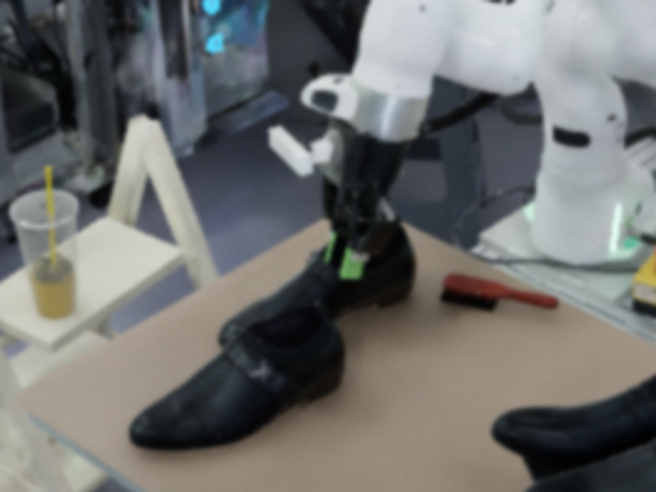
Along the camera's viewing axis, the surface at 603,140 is 2.46 m out.
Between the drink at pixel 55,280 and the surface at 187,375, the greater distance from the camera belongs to the drink at pixel 55,280.
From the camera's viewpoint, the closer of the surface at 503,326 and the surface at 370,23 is the surface at 370,23.
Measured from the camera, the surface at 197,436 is 2.06 m away.
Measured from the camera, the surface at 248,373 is 2.07 m away.
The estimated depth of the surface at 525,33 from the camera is 1.95 m.
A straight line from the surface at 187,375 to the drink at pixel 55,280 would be 0.49 m long.
